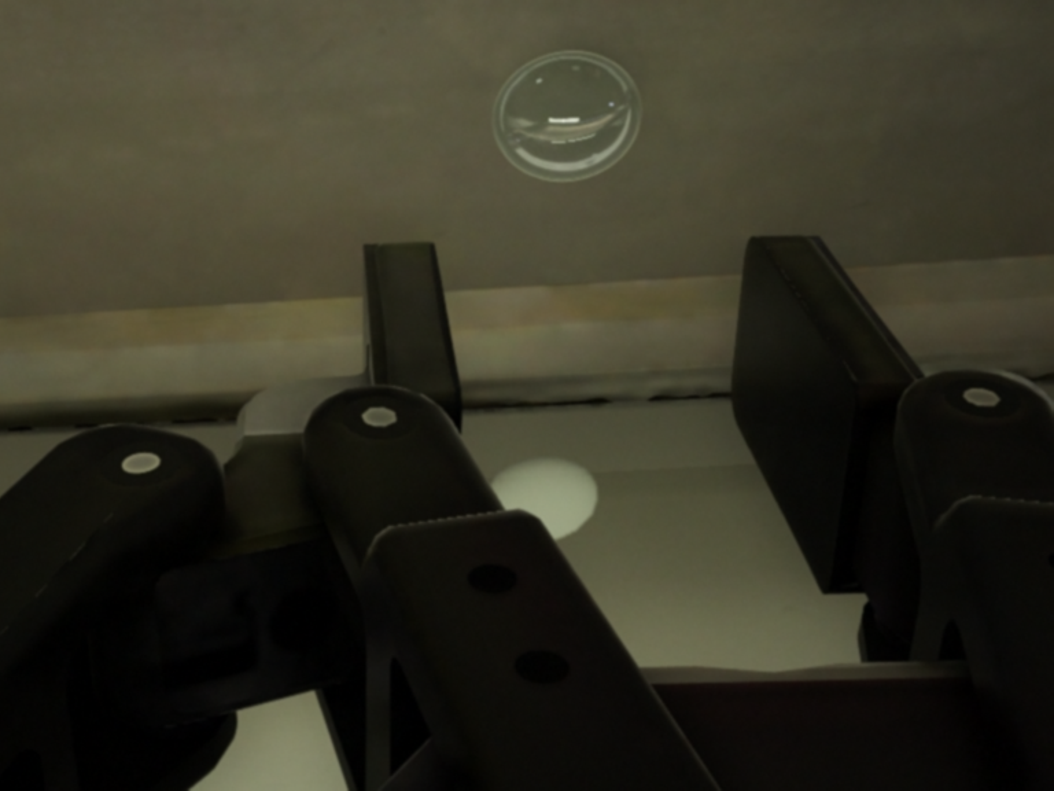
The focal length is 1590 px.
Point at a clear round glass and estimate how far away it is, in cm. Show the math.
Location: (603, 113)
Edge pixels: (493, 116), (641, 116)
Apparent size = 641 - 493 = 148 px
True size ≈ 1.9 cm
Distance from the camera = focal length * true size / apparent size = 1590 * 1.9 / 148 = 20.4 cm
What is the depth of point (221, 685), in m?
0.12
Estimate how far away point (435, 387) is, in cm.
13.6
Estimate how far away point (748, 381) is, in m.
0.17
